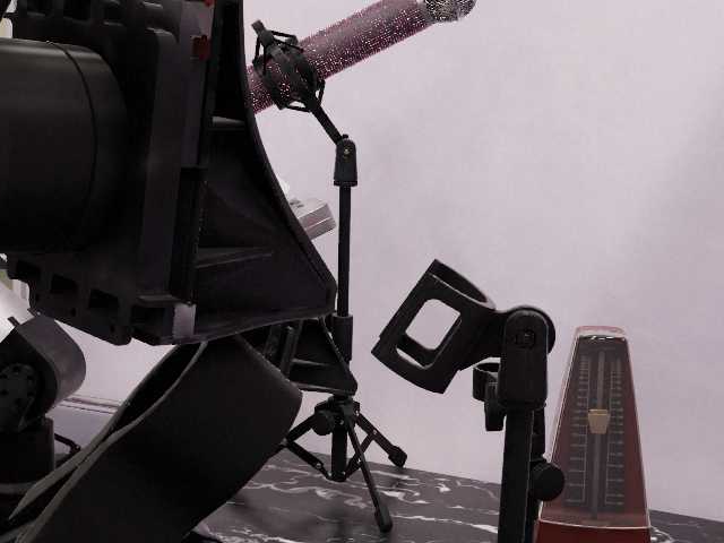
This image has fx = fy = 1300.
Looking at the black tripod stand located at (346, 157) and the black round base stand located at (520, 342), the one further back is the black tripod stand.
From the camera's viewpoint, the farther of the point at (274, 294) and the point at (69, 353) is the point at (69, 353).
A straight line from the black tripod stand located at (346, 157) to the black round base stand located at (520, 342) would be 572 millimeters long.
